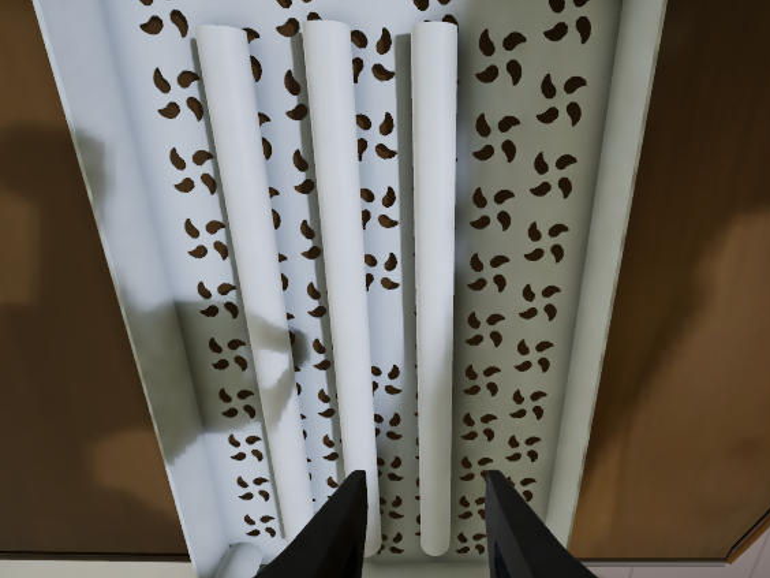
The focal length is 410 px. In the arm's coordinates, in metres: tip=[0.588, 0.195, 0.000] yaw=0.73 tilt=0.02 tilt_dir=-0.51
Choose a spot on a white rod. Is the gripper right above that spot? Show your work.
White rod: pixel (434, 223)
Spot straight below the gripper: (426, 328)
Offset right in the image ≈ 0.003 m
Offset up in the image ≈ 0.048 m
Image right, in the arm's axes = (cos(yaw), sin(yaw)) = (cos(0.73), sin(0.73)) = (0.745, 0.667)
Image up, in the arm's axes = (-sin(yaw), cos(yaw)) = (-0.667, 0.745)
Move = offset right * image right + offset up * image up = 0.003 * (0.745, 0.667) + 0.048 * (-0.667, 0.745) = (-0.030, 0.038) m
Target = tip + move = (0.588, 0.195) + (-0.030, 0.038) = (0.558, 0.233) m
Length of the move = sqrt((-0.030)^2 + 0.038^2) = 0.048 m
Lined up (within 0.02 m)? 0.048 >= 0.02, so no
